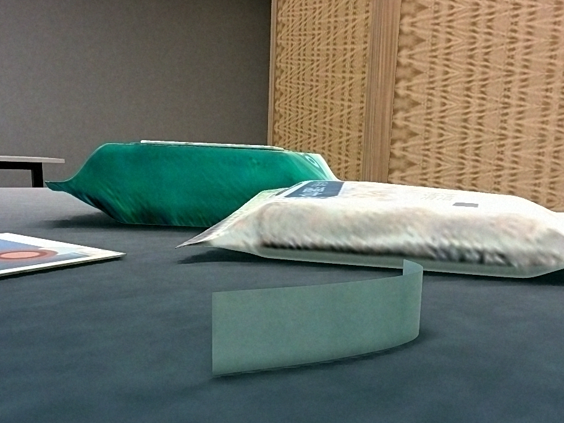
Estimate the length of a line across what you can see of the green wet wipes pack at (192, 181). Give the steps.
Physical size ≈ 5.6 cm
Endpoints: (191, 226), (194, 142)
Size in pixels = √((194 - 191)² + (226 - 142)²) = 84 px
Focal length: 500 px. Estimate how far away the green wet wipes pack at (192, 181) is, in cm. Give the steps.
Distance from the camera = focal length · physical size / size in pixels = 500 · 5.6 / 84 = 33.3 cm
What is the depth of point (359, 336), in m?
0.124
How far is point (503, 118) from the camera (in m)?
0.880
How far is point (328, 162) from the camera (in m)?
1.079
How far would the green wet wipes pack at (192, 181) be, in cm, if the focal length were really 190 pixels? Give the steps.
Distance from the camera = focal length · physical size / size in pixels = 190 · 5.6 / 84 = 12.7 cm
